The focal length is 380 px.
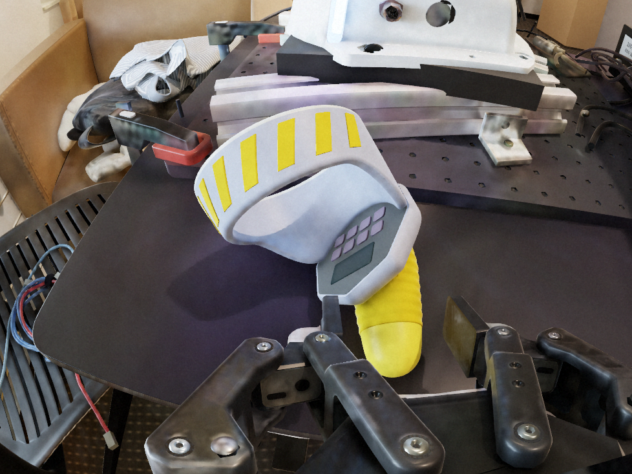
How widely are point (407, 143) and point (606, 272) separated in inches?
7.05

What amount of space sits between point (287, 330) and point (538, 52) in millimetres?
532

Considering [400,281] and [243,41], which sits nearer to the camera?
[400,281]

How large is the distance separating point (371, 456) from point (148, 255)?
0.203 metres

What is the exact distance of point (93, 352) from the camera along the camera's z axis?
0.605ft

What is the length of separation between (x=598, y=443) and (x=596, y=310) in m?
0.168

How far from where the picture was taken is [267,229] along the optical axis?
0.207 meters

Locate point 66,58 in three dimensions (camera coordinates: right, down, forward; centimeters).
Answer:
(-72.5, -49.5, 83.2)

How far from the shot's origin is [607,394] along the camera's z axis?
8.1 centimetres

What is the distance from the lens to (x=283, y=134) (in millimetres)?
136

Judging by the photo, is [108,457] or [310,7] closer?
[310,7]

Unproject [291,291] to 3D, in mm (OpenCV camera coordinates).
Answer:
(-14, 31, 211)

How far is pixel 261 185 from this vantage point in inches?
5.46

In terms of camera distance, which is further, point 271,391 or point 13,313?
point 13,313

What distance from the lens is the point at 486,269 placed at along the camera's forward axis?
0.706 ft

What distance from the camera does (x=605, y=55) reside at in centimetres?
37.2

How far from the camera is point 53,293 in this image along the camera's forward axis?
0.210m
